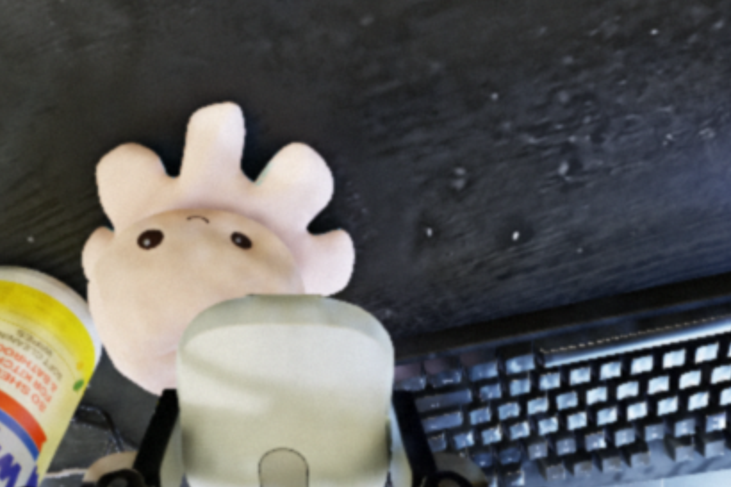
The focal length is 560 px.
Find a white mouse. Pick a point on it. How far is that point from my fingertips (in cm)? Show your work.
Where the fingertips would meet: pixel (286, 404), depth ≈ 17.6 cm
White mouse: pixel (287, 450), depth ≈ 14.6 cm
Forward = object depth - fingertip depth = 14.6 - 17.6 = -3.0 cm
Right of the fingertips ≈ 0.1 cm
Down from the fingertips ≈ 0.2 cm
Straight-line distance = sqrt(forward^2 + right^2 + down^2) = sqrt((-3.0)^2 + 0.1^2 + 0.2^2) = 3.0 cm
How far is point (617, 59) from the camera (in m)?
0.293
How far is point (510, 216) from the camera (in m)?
0.342
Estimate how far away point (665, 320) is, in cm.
34.6
